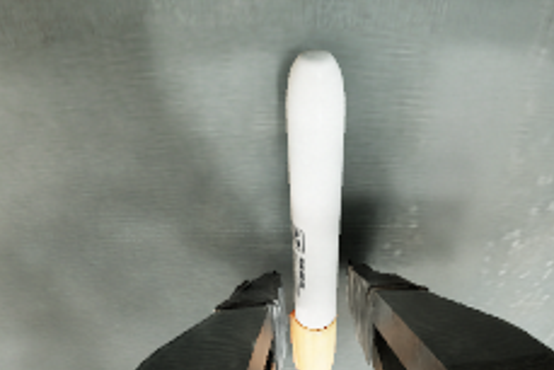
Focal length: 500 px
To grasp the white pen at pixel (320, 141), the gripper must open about 11 mm.
